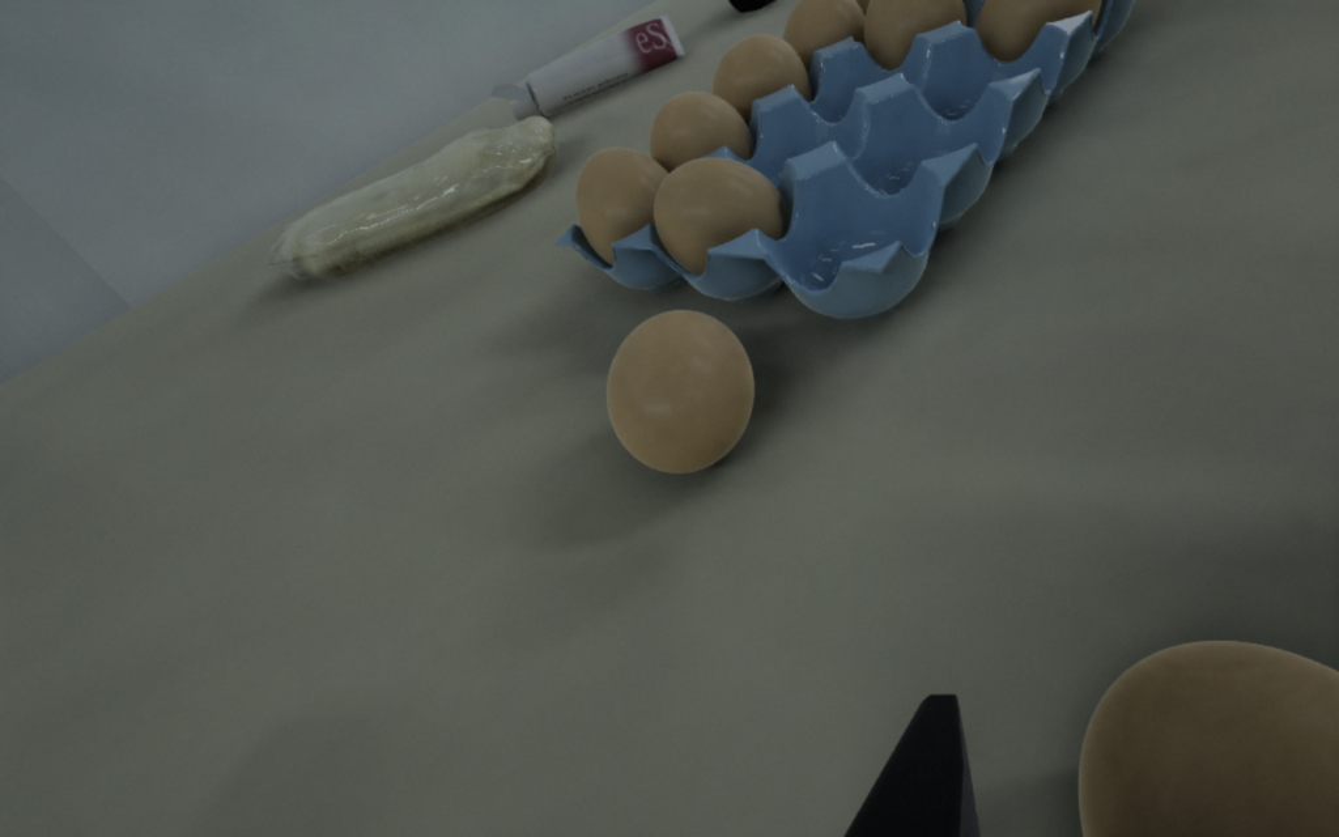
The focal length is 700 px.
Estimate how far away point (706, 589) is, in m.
0.166
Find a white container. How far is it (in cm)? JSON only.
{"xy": [568, 85], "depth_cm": 55.7}
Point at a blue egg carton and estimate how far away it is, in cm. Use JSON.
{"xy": [930, 130], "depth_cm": 24.5}
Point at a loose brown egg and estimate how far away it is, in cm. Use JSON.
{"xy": [687, 427], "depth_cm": 17.1}
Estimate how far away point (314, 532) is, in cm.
24.4
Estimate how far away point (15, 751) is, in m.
0.214
